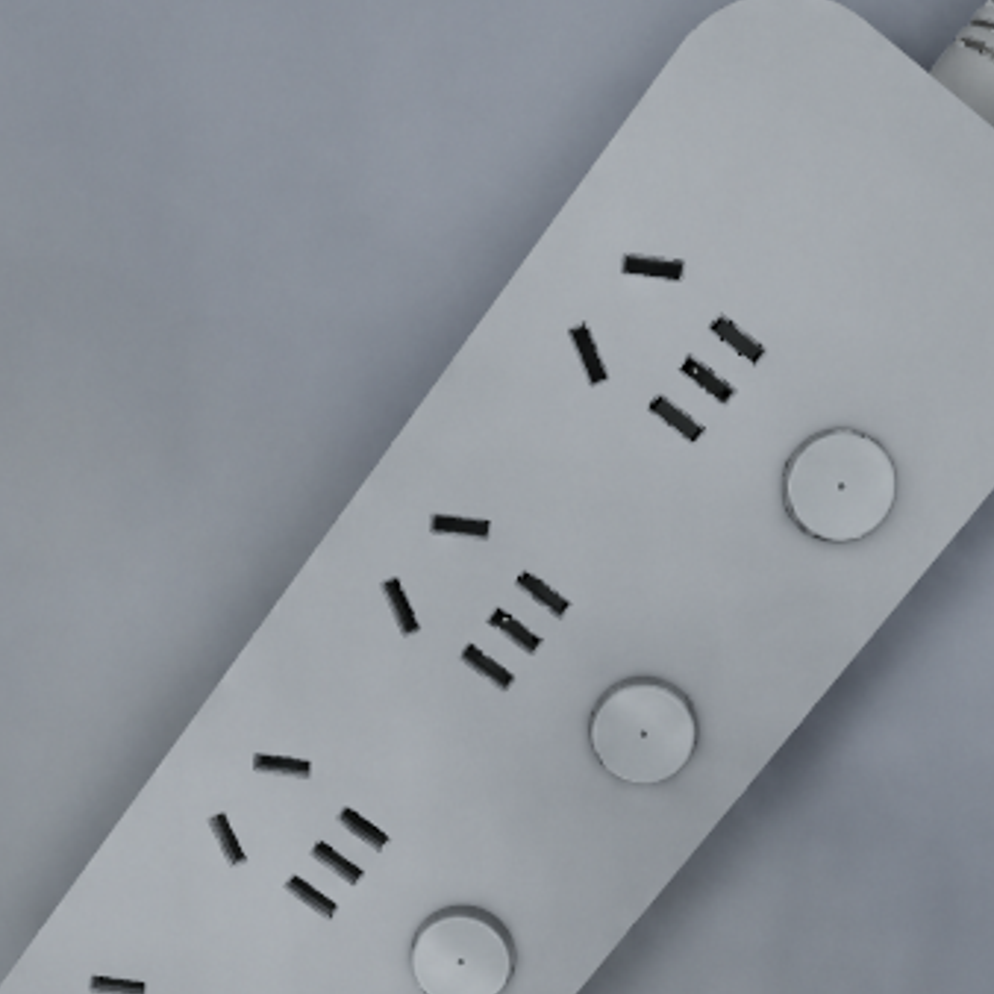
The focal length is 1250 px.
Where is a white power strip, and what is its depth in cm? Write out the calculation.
Position in the image: (219, 986)
Endpoints: (364, 479), (762, 767)
Span in the image = sqrt((762 - 364)^2 + (767 - 479)^2) = 491 px
True span ≈ 6.6 cm
Distance from the camera = focal length * true span / span in the image = 1250 * 6.6 / 491 = 16.8 cm
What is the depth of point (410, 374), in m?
0.194
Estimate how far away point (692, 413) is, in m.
0.164
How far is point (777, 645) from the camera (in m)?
0.169
